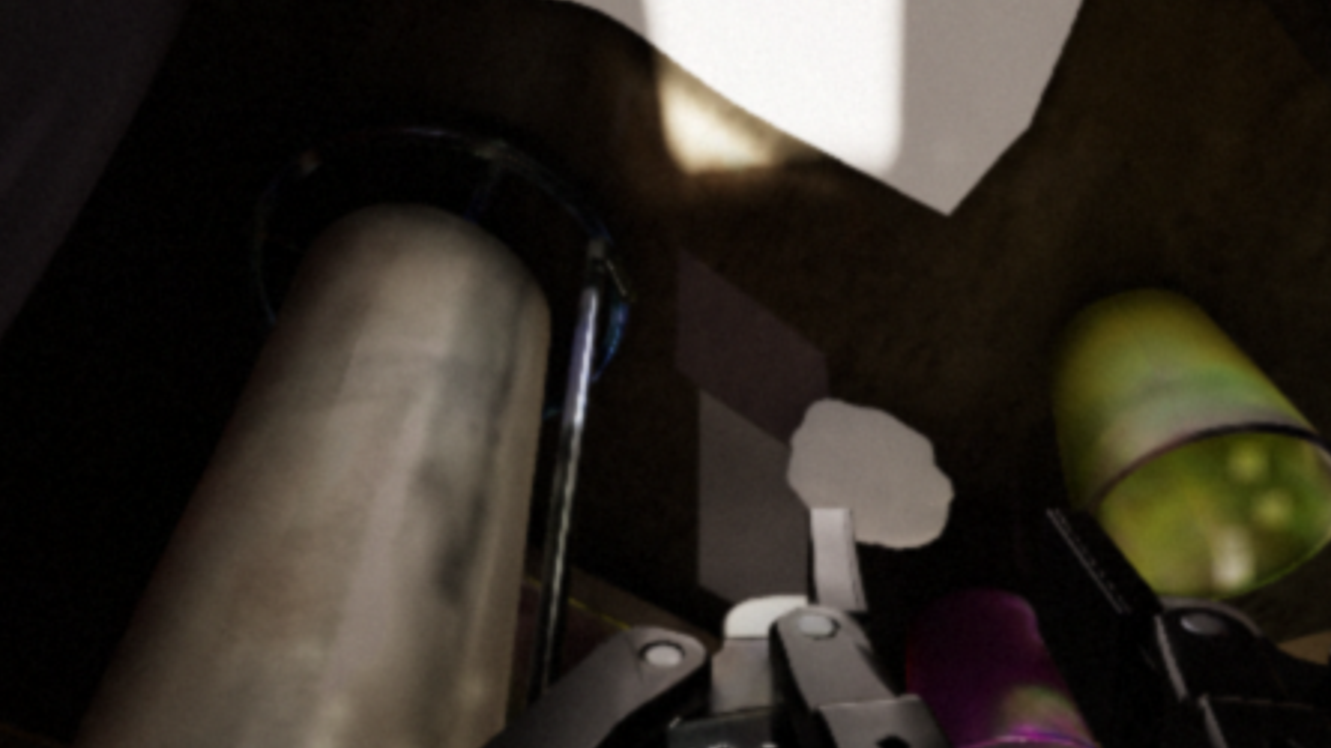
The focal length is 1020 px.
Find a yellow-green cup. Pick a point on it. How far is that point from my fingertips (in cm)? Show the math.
Where the fingertips would meet: at (941, 564), depth ≈ 16.9 cm
Yellow-green cup: at (1188, 474), depth ≈ 36.8 cm
Forward = object depth − fingertip depth = 36.8 − 16.9 = 19.9 cm
Right of the fingertips ≈ 12.6 cm
Down from the fingertips ≈ 0.2 cm
Straight-line distance = √(forward² + right² + down²) = √(19.9² + 12.6² + 0.2²) = 23.6 cm
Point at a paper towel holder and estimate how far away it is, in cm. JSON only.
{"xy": [506, 157], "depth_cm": 31.1}
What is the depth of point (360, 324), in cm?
27.2
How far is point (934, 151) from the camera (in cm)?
32.1
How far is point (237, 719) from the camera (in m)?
0.178
